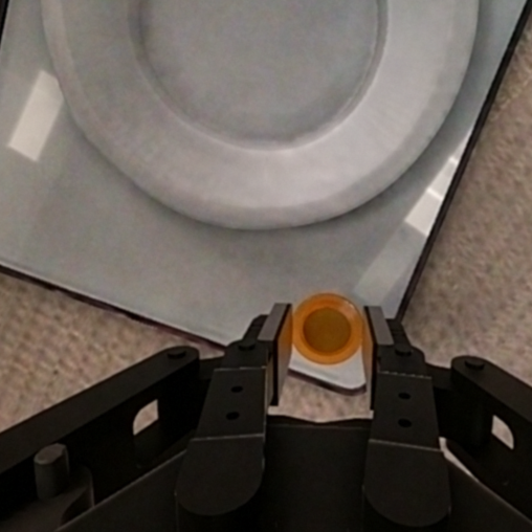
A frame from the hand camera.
Q: fingertip offset to the white plate near (356, 4) in gripper frame?
[A] right by 0.012 m, up by 0.135 m, forward by 0.043 m [B] right by 0.012 m, down by 0.135 m, forward by 0.043 m
[A]
